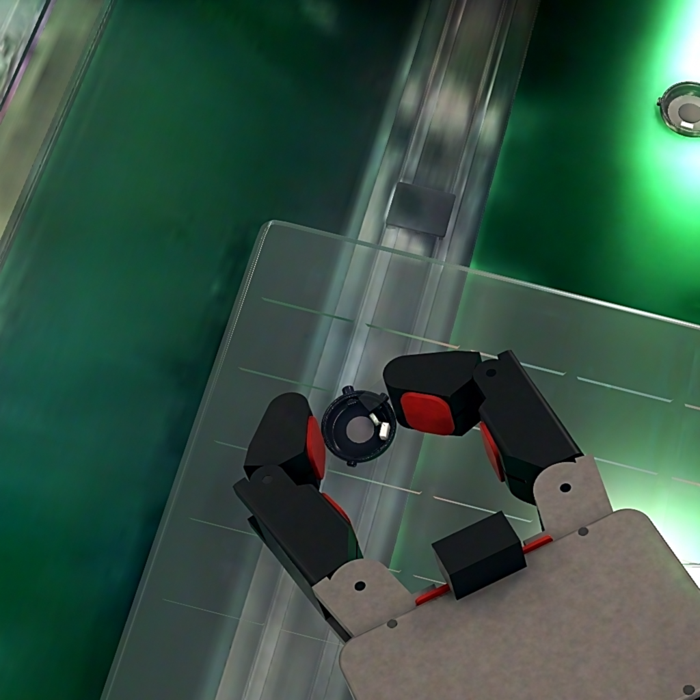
In this picture, how far from the camera is the dark round housing @ 345,415?
Its depth is about 961 mm.
Work out how far the point at 313,1 is from the camera's viewpoint.
Around 1178 mm.
Compare the depth of the point at 289,115 and the point at 340,571. Which is farther?
The point at 289,115 is the more distant one.
How far does the camera sit from the point at 154,218?
1085 mm, roughly.
Find the distance between the point at 672,685 and the dark round housing @ 345,415.
Looks like 287 mm.
Would you say the point at 672,685 lies more than 1000 mm from where the camera is?
No.
Depth reading at the point at 132,202?
Somewhere near 1090 mm.
In this picture, how far from the camera is the point at 165,43?
It's roughly 1156 mm from the lens.
